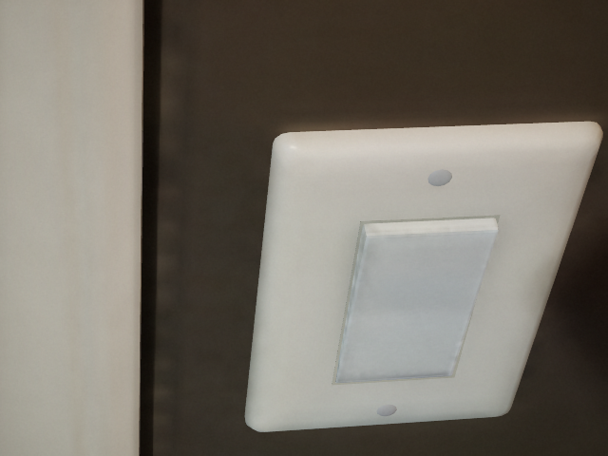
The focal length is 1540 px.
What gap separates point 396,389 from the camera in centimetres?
41.9

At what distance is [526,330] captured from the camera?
405mm

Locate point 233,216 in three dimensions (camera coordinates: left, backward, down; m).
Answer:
(0.017, -0.363, -0.003)

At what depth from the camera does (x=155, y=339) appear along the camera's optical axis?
0.40 metres

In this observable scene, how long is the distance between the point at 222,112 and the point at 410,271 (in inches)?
2.68

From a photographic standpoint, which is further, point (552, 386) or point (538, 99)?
point (552, 386)

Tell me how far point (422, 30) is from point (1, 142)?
0.09 m

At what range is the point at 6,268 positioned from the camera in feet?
1.15

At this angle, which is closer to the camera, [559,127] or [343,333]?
[559,127]

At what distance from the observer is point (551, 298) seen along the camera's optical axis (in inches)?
15.96

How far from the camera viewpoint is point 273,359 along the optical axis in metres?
0.40

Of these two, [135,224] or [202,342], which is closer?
[135,224]

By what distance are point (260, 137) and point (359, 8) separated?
4.2 centimetres

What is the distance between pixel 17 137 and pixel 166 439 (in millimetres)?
142

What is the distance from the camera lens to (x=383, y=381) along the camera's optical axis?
41.4 cm

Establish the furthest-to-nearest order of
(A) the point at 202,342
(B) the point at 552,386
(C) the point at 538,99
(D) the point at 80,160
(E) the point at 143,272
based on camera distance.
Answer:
1. (B) the point at 552,386
2. (A) the point at 202,342
3. (E) the point at 143,272
4. (C) the point at 538,99
5. (D) the point at 80,160

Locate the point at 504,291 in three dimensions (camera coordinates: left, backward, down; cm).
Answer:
(-5.1, -39.0, 1.6)

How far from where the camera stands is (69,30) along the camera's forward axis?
29.4cm

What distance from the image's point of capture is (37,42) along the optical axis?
296 millimetres

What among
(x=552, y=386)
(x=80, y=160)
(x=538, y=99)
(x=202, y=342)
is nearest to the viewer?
(x=80, y=160)

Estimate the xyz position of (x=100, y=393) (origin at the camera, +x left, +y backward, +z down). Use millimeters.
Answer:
(51, -387, 42)

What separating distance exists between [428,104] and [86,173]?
0.08m

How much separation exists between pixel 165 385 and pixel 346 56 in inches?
4.92
